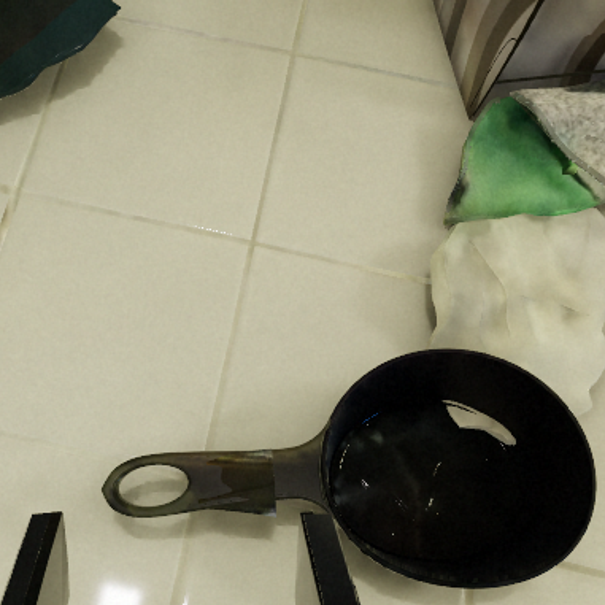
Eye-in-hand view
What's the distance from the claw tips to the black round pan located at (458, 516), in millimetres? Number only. 196
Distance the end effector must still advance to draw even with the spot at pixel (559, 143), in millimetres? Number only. 235
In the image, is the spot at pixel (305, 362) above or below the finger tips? above
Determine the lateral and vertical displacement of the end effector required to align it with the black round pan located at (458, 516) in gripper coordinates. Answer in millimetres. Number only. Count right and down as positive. [107, 85]
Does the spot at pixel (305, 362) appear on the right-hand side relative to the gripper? yes
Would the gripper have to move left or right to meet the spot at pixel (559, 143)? right
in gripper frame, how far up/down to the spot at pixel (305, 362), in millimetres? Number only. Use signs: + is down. 39
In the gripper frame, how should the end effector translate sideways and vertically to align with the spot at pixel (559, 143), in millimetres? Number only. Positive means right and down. [166, -47]
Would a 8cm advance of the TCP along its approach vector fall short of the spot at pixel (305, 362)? yes
